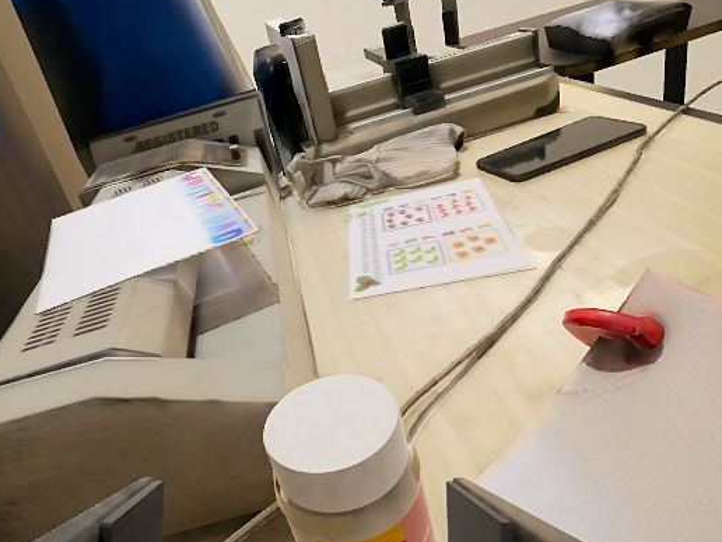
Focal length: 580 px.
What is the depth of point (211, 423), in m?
0.280
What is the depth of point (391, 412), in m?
0.210
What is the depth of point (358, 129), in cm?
75.2
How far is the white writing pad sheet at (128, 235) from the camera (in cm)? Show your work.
Physical span ≈ 15.2 cm
Edge pixels: (43, 267), (231, 197)
Span in pixels = √((231 - 43)² + (267 - 197)²) = 201 px
Depth = focal length × physical span / span in pixels = 580 × 15.2 / 201 = 43.9 cm
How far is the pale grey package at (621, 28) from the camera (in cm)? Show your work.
Physical span ≈ 8.0 cm
Edge pixels: (612, 0), (628, 50)
Span in pixels = √((628 - 612)² + (50 - 0)²) = 52 px
Depth = focal length × physical span / span in pixels = 580 × 8.0 / 52 = 89.2 cm
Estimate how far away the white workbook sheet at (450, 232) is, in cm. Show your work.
Physical span ≈ 15.0 cm
Edge pixels: (349, 250), (507, 223)
Span in pixels = √((507 - 349)² + (250 - 223)²) = 160 px
Depth = focal length × physical span / span in pixels = 580 × 15.0 / 160 = 54.4 cm
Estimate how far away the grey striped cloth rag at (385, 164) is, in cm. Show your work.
Physical span ≈ 20.5 cm
Edge pixels: (292, 184), (458, 150)
Span in pixels = √((458 - 292)² + (184 - 150)²) = 169 px
Depth = focal length × physical span / span in pixels = 580 × 20.5 / 169 = 70.4 cm
